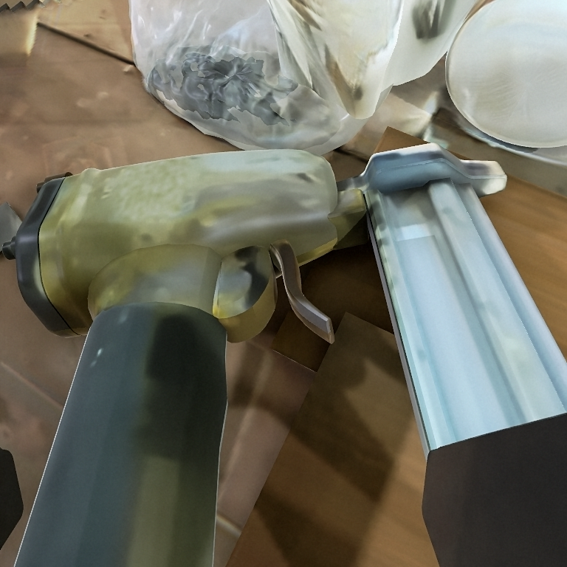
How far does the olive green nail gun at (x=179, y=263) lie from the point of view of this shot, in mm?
Roughly 166 mm.
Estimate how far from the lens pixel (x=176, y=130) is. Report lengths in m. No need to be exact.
About 0.27 m from the camera.
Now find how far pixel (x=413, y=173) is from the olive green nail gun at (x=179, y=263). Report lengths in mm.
~90 mm
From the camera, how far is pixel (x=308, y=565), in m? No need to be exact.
Its depth is about 0.17 m.
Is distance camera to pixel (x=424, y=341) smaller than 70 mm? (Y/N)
N
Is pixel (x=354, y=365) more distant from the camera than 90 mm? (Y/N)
Y
